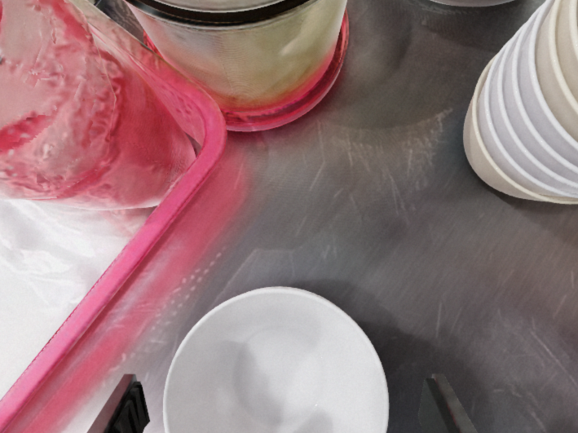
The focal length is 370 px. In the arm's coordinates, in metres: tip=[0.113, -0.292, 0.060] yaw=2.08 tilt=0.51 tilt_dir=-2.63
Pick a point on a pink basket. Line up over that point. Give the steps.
Pink basket: at (201, 110)
Going straight down, the gripper lands at: (287, 357)
Error right in the image: about -0.043 m
Error up in the image: about 0.125 m
Image right, in the arm's axes = (cos(yaw), sin(yaw)) = (cos(2.08), sin(2.08)) = (-0.487, 0.873)
Image up, in the arm's axes = (-sin(yaw), cos(yaw)) = (-0.873, -0.487)
Move = error right * image right + error up * image up = -0.043 * (-0.487, 0.873) + 0.125 * (-0.873, -0.487) = (-0.088, -0.098) m
Target = tip + move = (0.113, -0.292) + (-0.088, -0.098) = (0.025, -0.390) m
Length of the move = sqrt((-0.088)^2 + (-0.098)^2) = 0.132 m
Lined up already (within 0.02 m)? 0.132 >= 0.02, so no
